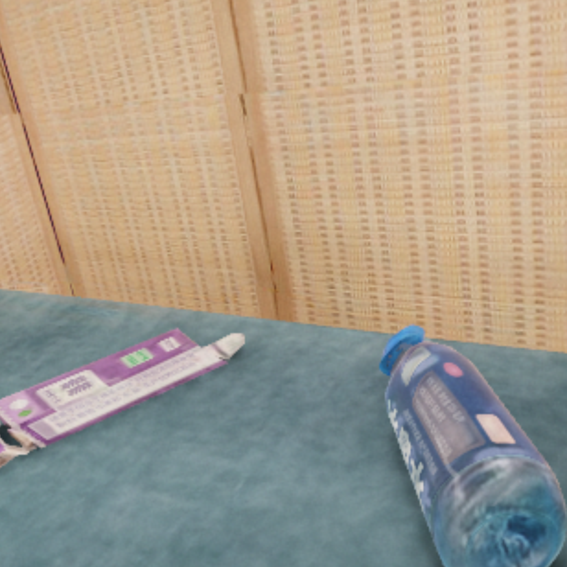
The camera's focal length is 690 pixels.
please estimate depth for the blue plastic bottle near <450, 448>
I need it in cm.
approx. 41.3 centimetres
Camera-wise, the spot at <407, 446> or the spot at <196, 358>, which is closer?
the spot at <407, 446>
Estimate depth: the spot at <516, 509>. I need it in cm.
approx. 36.5 centimetres
